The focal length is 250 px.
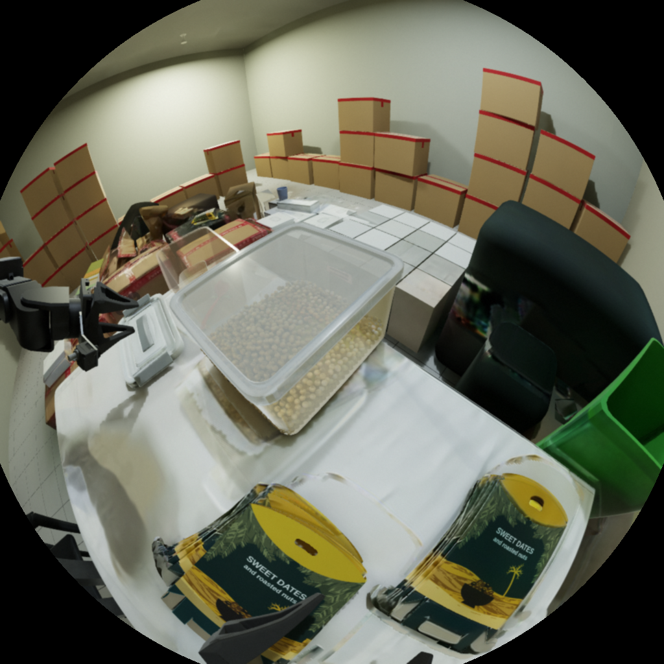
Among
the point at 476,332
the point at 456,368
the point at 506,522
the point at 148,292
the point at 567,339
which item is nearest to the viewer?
the point at 506,522

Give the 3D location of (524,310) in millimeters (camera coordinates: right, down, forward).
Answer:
(684, -77, 683)

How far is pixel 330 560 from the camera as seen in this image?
169 mm

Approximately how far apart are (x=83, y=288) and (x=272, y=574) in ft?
1.342

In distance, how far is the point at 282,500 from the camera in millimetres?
217

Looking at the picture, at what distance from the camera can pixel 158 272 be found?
1.273 m

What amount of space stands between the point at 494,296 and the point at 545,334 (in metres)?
0.250

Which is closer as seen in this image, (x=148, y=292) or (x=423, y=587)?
(x=423, y=587)

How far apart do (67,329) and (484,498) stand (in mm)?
568

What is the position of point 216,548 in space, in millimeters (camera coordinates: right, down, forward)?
(-124, 233, 171)

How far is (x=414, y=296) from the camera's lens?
1068 millimetres

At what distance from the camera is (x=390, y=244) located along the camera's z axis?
1368 millimetres

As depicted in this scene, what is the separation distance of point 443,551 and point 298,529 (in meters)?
0.168

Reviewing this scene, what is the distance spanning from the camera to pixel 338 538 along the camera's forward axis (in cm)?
19.2

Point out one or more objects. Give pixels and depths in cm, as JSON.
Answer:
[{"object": "white lid", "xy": [148, 342], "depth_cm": 41.1}]

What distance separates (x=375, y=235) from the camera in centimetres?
143.8

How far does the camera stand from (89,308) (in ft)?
0.782

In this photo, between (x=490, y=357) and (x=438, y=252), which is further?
(x=438, y=252)
